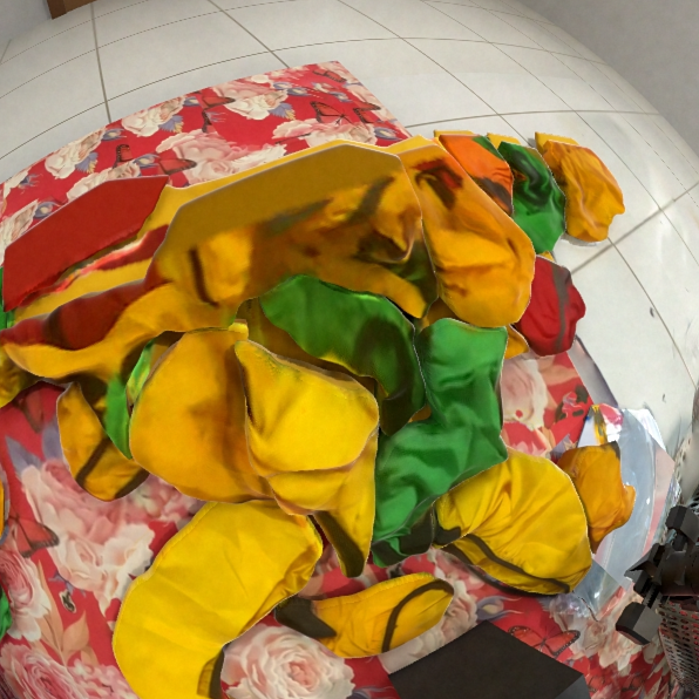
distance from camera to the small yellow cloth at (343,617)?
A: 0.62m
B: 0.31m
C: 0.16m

B: 0.31m

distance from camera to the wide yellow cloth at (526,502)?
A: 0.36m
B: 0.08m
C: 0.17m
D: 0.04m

A: 0.36m

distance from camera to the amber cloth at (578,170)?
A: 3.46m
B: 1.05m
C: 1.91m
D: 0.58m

D: 0.58m

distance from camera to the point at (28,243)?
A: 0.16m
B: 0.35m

B: 0.35m

